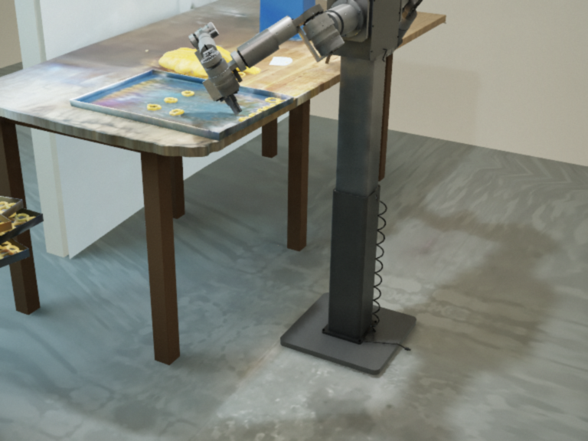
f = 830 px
* **the spot at pixel (8,194) observed depth:** 3.7 m
* **camera-to-spot at pixel (58,65) distance:** 3.8 m
* **the spot at pixel (338,319) depth estimate:** 3.7 m
* **the spot at pixel (226,47) camera distance:** 4.2 m
* **the spot at pixel (183,61) camera range:** 3.8 m
* **the spot at pixel (357,253) camera distance:** 3.5 m
* **the spot at pixel (165,57) z distance from camera:** 3.8 m
